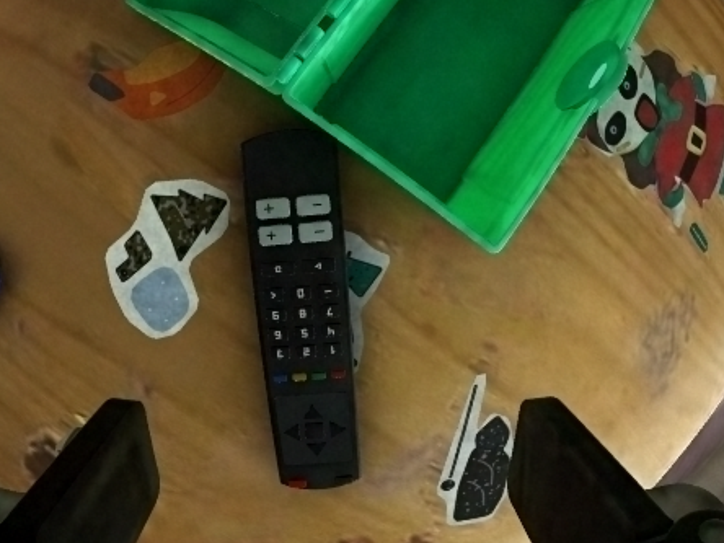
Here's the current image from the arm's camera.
(1) In this picture, how far from the camera is point <659, 406>? Round it. Answer in a sentence.
Solution: Relative to the camera, point <659, 406> sits at a depth of 0.23 m.
(2) Who's closer to the camera, the black remote control at <302, 281> or point <697, 361>? Answer in a sentence.
Solution: Of the black remote control at <302, 281> and point <697, 361>, nearest the camera position is the black remote control at <302, 281>.
(3) I'd like the distance from the camera to point <450, 326>. Round it. Answer in a sentence.
Solution: Measured from the camera, point <450, 326> is 0.20 m away.
(4) In this photo, does point <144, 320> lie less than 0.1 m from the point the shot was taken from?
Solution: no
(5) Estimate depth: point <61, 225>. Round it. Answer in a sentence.
Solution: From where the picture was taken, point <61, 225> is about 0.18 m away.
(6) Give me the depth of point <449, 28>. Round it. Answer in a sentence.
Solution: The range from the camera to point <449, 28> is 0.17 m.
